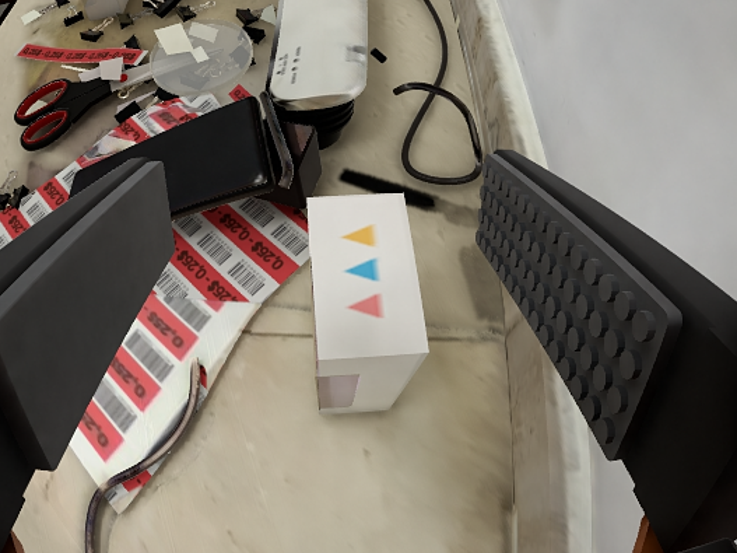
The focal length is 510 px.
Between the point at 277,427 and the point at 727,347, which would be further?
the point at 277,427

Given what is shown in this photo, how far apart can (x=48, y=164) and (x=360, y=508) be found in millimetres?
405

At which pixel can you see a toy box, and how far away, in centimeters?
[365, 332], 21.2 centimeters

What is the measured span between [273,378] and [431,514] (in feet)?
0.464

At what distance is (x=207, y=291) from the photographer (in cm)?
35.8

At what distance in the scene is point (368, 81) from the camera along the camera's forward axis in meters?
0.460

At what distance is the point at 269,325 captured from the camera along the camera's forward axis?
35.3 cm

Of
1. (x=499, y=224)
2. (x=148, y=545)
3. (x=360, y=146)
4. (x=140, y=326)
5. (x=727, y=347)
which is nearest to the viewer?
(x=727, y=347)

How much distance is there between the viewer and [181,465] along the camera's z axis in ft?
1.006

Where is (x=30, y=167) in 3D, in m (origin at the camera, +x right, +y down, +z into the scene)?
(-0.320, -0.109, 0.401)

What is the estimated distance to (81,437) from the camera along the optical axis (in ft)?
1.000

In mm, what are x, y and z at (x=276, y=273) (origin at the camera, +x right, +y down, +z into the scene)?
(-67, -2, 366)

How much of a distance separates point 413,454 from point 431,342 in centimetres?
8.0

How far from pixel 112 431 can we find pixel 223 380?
8.9cm

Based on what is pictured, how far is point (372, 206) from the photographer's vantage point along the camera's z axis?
0.779ft

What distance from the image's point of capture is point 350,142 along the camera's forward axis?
1.399 feet

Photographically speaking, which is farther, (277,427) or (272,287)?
(272,287)

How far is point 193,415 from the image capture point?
31.6cm

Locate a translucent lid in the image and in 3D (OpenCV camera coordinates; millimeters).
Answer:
(214, 39), at (-149, -240, 455)
